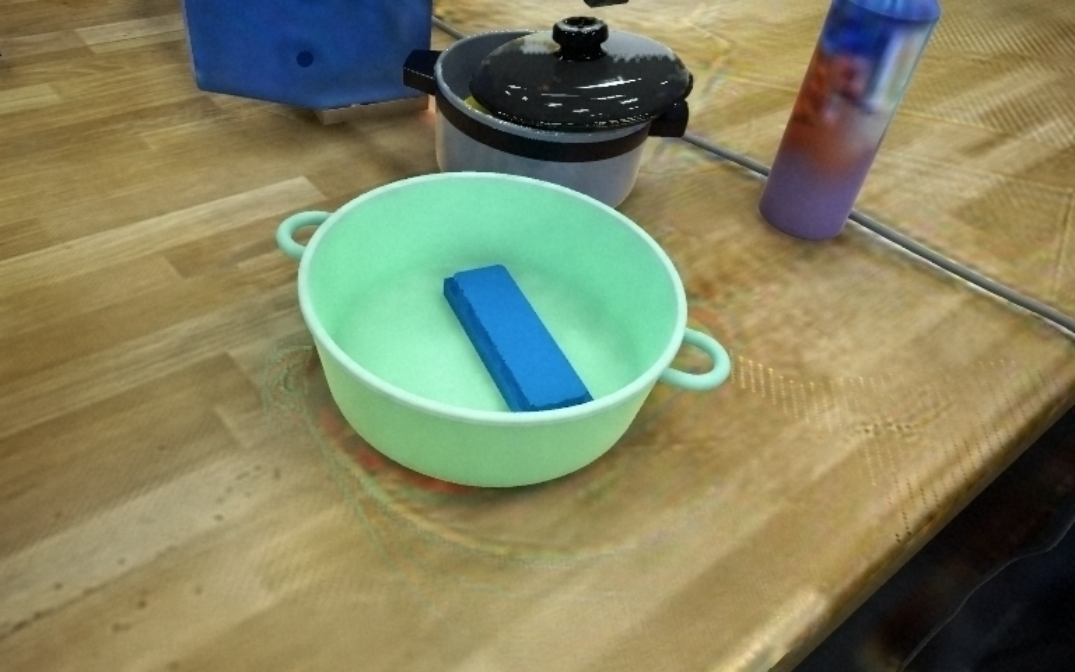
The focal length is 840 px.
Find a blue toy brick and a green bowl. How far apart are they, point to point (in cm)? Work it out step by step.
Blue toy brick: at (529, 360), depth ≈ 35.9 cm
Green bowl: at (378, 240), depth ≈ 38.1 cm
Offset across the image ≈ 8.7 cm
Depth offset = 38.1 − 35.9 = 2.2 cm
Total distance = √(offset across the image² + depth offset²) = √(8.7² + 2.2²) = 9.0 cm
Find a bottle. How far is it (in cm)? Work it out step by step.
Position in the image: (867, 48)
Opposite edges: (799, 88), (888, 129)
Apparent size = √((888 − 799)² + (129 − 88)²) = 98 px
Actual size ≈ 5.1 cm
Distance = focal length × actual size ÷ apparent size = 840 × 5.1 ÷ 98 = 43.7 cm
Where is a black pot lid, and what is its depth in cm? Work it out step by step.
Position in the image: (627, 91)
Opposite edges: (472, 74), (692, 74)
Apparent size = 692 − 472 = 220 px
Actual size ≈ 11.7 cm
Distance = focal length × actual size ÷ apparent size = 840 × 11.7 ÷ 220 = 44.7 cm
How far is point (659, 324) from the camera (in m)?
0.355
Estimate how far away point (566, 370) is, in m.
0.357
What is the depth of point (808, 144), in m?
0.454
